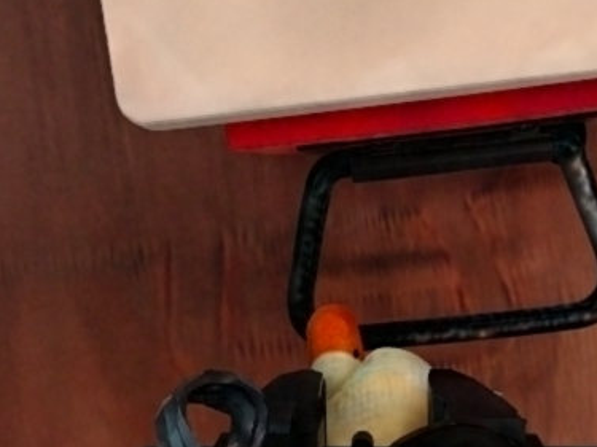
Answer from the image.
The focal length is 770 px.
Query: the depth at the point at (457, 202)?
Result: Approximately 26.6 centimetres.
Query: Depth reading at the point at (507, 204)?
Result: Around 26.5 centimetres.
Query: In terms of distance to the camera, which is greater: the point at (193, 395) or the point at (107, 388)?
Result: The point at (107, 388).
Query: Quick one: depth of the point at (201, 323)?
Result: The camera is 27.7 centimetres from the point at (201, 323).
Query: what is distance of the point at (467, 334) to the camera
Result: Maybe 23.1 centimetres.
